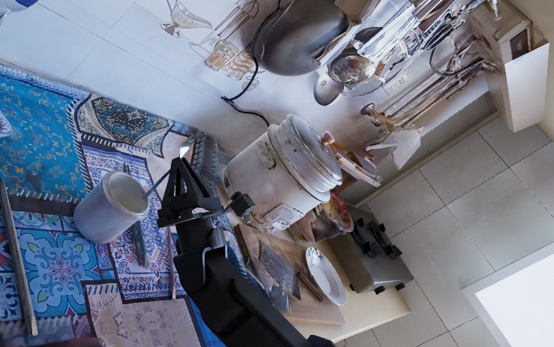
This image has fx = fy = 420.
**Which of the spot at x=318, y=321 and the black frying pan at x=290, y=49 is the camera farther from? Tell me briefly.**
The spot at x=318, y=321 lies farther out.

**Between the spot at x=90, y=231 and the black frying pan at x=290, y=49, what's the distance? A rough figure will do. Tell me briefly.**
About 54 centimetres.

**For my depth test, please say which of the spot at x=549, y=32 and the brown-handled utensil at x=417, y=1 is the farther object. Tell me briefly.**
That's the spot at x=549, y=32.

